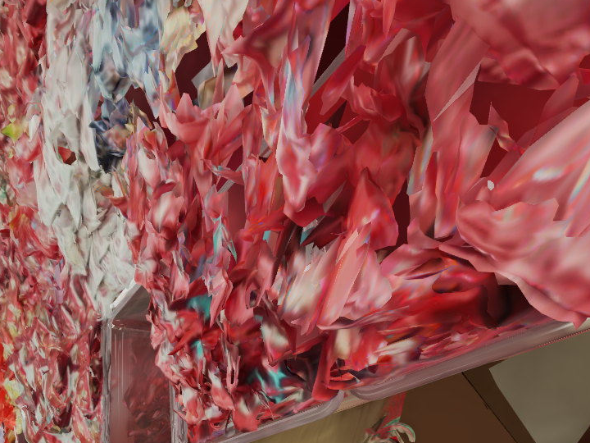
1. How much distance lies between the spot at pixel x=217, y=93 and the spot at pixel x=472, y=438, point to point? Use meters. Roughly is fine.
Close to 0.41 m.
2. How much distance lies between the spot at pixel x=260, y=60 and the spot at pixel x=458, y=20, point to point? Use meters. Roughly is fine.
Close to 0.07 m.
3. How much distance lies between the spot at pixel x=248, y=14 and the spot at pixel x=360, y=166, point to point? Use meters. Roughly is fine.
Close to 0.07 m.
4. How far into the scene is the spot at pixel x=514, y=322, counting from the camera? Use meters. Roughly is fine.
Depth: 0.15 m.
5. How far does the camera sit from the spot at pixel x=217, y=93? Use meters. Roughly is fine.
Its depth is about 0.25 m.
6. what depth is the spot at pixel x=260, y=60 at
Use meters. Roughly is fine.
The spot at pixel x=260, y=60 sits about 0.16 m away.
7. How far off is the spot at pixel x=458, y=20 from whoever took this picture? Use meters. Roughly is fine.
Looks like 0.12 m.
